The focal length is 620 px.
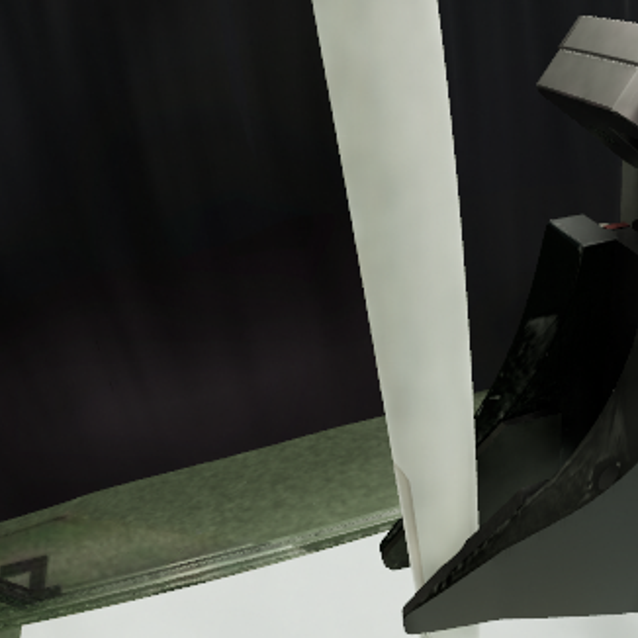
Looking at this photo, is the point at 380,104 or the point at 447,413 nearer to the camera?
the point at 380,104

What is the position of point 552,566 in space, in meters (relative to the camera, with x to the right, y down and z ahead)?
(0.063, 0.065, 0.150)

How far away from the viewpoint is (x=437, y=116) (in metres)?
0.105

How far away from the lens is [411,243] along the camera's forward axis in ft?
0.375

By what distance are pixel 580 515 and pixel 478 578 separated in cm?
3.6

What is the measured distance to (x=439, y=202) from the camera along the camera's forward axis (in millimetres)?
112

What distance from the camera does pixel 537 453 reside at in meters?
0.180

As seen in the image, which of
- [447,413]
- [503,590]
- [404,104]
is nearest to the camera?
[404,104]

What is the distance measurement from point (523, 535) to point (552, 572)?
1.9 cm

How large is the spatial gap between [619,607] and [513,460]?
57mm

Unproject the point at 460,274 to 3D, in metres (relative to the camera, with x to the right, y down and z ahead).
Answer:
(0.028, -0.009, 0.123)

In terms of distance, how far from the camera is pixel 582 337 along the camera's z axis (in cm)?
16.6

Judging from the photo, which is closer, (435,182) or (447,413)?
(435,182)

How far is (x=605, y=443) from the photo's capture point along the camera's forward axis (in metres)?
0.137

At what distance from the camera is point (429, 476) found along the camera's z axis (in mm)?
145

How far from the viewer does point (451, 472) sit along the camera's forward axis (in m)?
0.144

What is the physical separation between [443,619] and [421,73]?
147 millimetres

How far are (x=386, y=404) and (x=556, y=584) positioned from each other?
75mm

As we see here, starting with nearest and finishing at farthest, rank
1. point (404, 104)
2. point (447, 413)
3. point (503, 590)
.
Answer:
point (404, 104), point (447, 413), point (503, 590)

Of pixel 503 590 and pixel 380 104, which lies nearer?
pixel 380 104

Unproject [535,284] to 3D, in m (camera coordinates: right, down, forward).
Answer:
(0.062, -0.011, 0.174)

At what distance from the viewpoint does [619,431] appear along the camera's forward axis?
0.437 ft
